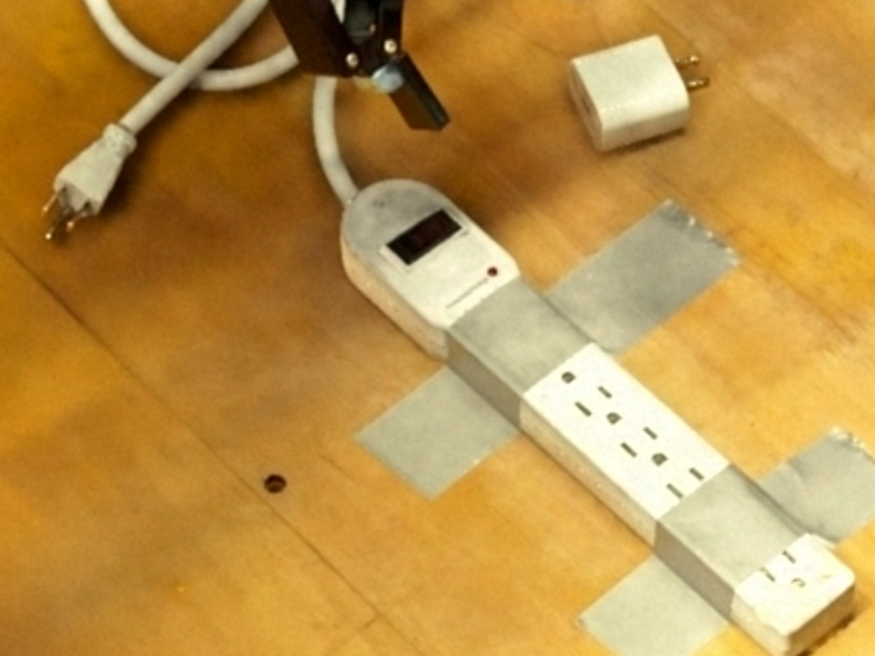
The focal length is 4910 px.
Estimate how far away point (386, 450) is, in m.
2.108
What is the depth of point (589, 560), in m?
2.086
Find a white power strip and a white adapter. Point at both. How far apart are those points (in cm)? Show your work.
White power strip: at (578, 409), depth ≈ 209.6 cm
White adapter: at (611, 104), depth ≈ 219.1 cm
Gap in the image plane ≈ 13.5 cm
Depth gap = 219.1 - 209.6 = 9.5 cm
Distance = √(gap in the image plane² + depth gap²) = √(13.5² + 9.5²) = 16.5 cm
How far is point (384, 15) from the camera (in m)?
1.964
